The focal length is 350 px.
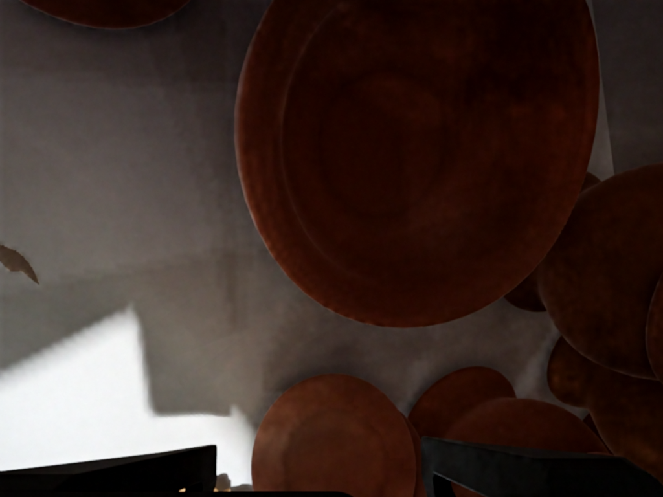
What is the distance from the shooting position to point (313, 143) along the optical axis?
0.394 feet

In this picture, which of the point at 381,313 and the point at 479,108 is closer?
the point at 381,313

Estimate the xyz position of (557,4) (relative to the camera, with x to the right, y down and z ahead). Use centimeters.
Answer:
(6.2, -6.6, 9.6)

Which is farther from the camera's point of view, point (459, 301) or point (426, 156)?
point (426, 156)

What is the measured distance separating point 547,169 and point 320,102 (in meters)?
0.08

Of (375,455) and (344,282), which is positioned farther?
(375,455)

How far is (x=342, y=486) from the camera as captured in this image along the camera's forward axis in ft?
0.41

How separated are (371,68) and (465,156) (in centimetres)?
4.9

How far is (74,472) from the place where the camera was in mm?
65

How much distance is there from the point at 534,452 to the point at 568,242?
0.09 meters

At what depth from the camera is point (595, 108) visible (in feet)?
0.36

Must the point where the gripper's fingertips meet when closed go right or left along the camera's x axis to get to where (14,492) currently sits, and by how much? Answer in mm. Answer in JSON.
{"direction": "left", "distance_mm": 47}

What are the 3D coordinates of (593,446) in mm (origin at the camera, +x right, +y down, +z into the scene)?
(107, 81, 145)

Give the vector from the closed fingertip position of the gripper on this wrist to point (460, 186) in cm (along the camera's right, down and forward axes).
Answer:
(5.5, -10.2, 0.9)

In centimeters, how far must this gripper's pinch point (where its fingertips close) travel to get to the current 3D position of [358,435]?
1.7

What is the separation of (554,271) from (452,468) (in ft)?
0.28

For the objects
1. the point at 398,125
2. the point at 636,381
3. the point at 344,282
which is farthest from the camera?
the point at 636,381

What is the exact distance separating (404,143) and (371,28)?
1.60 inches

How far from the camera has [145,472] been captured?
0.08 metres

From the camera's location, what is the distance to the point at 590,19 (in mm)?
99

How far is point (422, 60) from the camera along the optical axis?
0.402ft

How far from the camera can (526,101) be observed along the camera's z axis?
122 millimetres

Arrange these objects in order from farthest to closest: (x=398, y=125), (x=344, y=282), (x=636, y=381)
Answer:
(x=636, y=381), (x=398, y=125), (x=344, y=282)

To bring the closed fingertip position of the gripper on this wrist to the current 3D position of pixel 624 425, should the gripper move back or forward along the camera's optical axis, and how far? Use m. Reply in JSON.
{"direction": "forward", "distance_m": 0.041}

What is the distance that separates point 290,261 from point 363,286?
2.8cm

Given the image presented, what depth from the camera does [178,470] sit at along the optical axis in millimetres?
99

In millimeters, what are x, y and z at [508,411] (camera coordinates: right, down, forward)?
(78, 72, 155)
